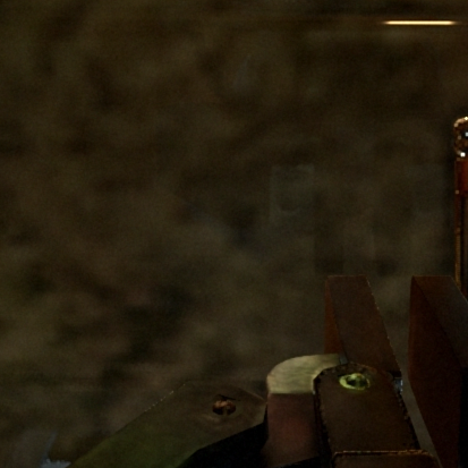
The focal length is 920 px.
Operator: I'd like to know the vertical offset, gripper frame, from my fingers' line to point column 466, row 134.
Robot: up by 3.1 cm
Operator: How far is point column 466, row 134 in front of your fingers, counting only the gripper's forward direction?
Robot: 2.0 cm
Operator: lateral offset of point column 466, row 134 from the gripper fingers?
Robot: right by 1.7 cm
